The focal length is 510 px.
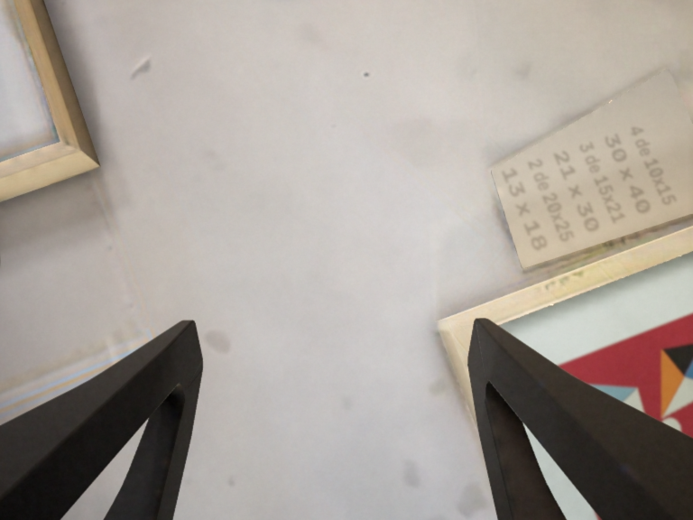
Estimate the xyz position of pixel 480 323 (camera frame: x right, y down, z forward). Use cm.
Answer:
(2.9, 1.4, 11.0)

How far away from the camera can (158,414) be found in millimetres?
104

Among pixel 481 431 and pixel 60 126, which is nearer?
pixel 481 431

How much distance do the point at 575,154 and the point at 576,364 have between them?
9.5 cm

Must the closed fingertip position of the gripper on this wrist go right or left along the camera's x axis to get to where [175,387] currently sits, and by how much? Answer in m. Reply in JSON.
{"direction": "left", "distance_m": 0.033}

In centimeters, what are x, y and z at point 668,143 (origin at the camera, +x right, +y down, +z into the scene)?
(14.9, -5.4, 23.4)

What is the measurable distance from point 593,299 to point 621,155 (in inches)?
2.90

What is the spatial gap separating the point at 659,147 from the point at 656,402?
11.5cm

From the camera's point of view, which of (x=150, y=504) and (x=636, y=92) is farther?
(x=636, y=92)

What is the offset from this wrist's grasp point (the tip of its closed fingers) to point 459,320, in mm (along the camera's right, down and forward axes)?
(46, 5, 77)

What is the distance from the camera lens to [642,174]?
0.755 ft

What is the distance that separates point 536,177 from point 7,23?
0.772 feet

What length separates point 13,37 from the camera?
21.0 cm

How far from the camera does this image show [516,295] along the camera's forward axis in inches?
7.81

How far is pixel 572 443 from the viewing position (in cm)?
6.9

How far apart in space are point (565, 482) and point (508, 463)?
115mm

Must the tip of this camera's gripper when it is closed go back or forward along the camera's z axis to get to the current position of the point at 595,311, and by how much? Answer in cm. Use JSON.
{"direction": "forward", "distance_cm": 8.5}

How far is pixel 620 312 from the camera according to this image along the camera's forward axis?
0.204 metres

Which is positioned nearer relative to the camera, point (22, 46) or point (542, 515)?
point (542, 515)

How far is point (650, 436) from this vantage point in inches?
2.52

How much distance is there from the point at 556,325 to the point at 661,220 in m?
0.077

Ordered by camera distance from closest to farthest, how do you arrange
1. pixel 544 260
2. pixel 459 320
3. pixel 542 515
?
1. pixel 542 515
2. pixel 459 320
3. pixel 544 260

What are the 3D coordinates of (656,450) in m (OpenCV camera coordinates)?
(0.037, 0.023, 0.061)

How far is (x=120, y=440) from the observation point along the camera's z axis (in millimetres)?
78

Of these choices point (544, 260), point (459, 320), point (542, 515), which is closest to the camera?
point (542, 515)

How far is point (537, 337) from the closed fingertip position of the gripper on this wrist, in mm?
114

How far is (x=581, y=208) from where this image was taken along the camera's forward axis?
0.740 ft
